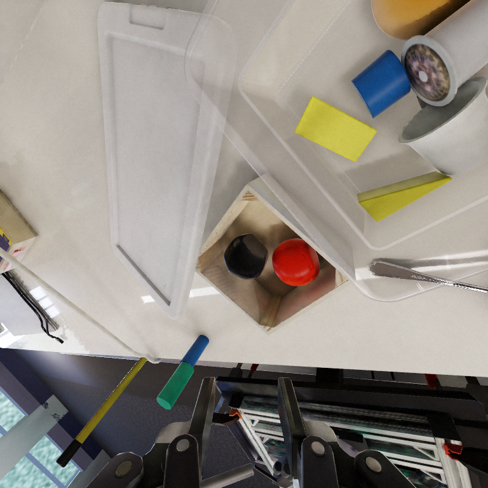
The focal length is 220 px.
| Wrist-cam up/down from the gripper's centerline toward the surface at (385, 88) | up |
| offset to the white tote lid seen at (142, 93), gripper frame (cm) | 11 to the left / 23 up / 12 forward |
| L/R of the short blue toy cylinder seen at (377, 91) w.r.t. gripper | right |
| gripper tip distance to the yellow toy block seen at (342, 135) (cm) | 21 |
| fingertip move to the surface at (255, 261) (cm) | 1 to the right / 6 up / 12 forward |
| fingers-to-short blue toy cylinder seen at (377, 91) vertical offset, gripper frame (cm) | 20 up |
| the surface at (385, 88) side relative to gripper (left/right) | right |
| L/R of the surface at (108, 211) w.r.t. gripper | left |
